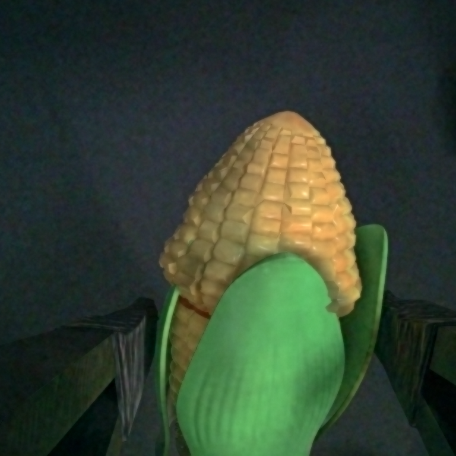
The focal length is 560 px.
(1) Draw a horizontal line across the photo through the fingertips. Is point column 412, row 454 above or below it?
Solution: below
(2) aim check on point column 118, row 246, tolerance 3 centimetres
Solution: nope
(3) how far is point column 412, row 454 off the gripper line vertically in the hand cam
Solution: down 13.9 centimetres
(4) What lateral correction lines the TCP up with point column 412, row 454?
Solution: right 8.2 centimetres
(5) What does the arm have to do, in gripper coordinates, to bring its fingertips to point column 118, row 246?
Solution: left 5.5 centimetres, down 3.7 centimetres, forward 10.9 centimetres
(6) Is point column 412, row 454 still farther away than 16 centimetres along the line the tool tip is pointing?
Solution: nope
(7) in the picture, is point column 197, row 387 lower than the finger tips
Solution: yep
